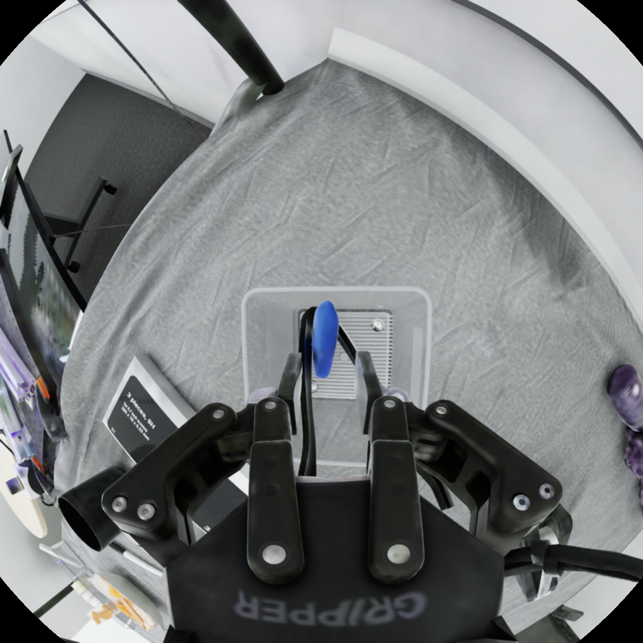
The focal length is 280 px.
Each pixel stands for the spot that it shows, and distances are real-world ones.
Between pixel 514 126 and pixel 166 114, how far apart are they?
1.565 metres

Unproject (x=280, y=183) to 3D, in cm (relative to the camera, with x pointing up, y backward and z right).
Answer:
(12.1, -22.7, -3.6)

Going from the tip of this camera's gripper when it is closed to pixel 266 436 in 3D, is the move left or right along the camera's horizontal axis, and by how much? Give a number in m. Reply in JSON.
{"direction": "left", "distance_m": 0.021}

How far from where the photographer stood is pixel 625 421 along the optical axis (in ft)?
0.532

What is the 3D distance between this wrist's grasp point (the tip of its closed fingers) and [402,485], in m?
0.086

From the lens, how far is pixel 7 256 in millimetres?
330

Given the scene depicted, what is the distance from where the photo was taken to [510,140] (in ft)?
0.568

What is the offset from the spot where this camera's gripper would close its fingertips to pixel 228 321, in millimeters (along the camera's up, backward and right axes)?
(24, -98, -86)

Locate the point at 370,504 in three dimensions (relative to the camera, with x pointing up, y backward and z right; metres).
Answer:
(-0.045, -0.058, 0.012)

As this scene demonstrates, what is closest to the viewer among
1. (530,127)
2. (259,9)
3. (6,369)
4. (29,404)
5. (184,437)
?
(184,437)

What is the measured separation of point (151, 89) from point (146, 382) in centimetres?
141.1

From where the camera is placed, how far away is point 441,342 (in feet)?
0.706

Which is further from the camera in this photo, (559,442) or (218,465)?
(559,442)

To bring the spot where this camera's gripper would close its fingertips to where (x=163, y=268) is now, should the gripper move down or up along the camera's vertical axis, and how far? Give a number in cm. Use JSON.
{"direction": "up", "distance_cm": 7.7}

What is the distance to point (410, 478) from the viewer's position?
2.44 inches

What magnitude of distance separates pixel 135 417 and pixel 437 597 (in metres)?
0.309

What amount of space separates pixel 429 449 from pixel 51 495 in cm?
67.0

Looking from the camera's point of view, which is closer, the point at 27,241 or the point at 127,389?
the point at 127,389

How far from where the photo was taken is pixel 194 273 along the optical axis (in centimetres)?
24.4

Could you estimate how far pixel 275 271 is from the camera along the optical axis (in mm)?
232

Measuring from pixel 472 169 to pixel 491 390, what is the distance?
0.639ft

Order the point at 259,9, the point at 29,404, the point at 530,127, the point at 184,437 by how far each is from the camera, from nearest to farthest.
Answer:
the point at 184,437 < the point at 530,127 < the point at 259,9 < the point at 29,404

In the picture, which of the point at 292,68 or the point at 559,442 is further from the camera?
the point at 292,68

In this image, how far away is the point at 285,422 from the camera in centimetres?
8.9

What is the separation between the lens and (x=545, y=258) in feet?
0.638

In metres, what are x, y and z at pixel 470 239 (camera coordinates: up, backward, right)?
(0.068, -0.206, 0.123)

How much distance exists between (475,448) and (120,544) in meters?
0.613
